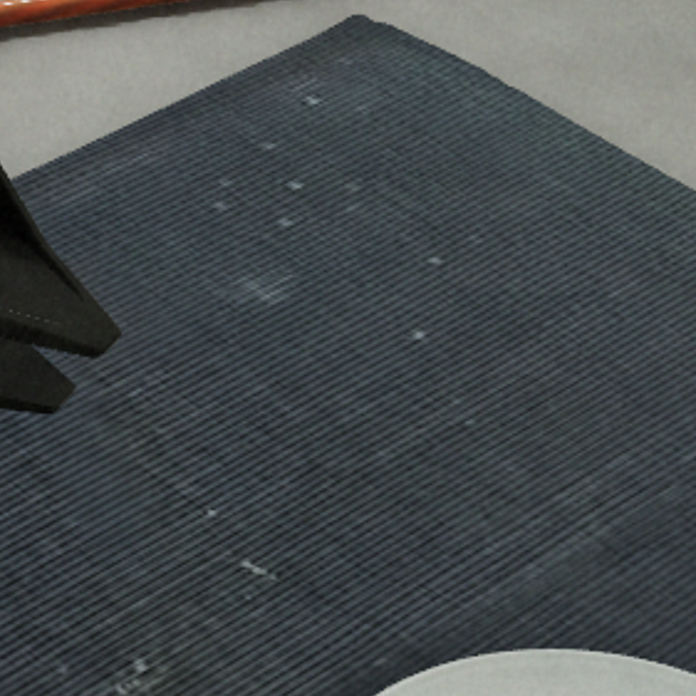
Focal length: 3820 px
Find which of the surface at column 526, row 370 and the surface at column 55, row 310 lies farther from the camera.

surface at column 526, row 370

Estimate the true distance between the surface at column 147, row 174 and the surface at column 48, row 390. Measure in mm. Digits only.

202

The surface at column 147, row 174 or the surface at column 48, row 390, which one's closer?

surface at column 48, row 390

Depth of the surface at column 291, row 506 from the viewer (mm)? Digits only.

1005

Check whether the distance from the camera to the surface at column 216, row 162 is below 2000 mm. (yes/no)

Yes

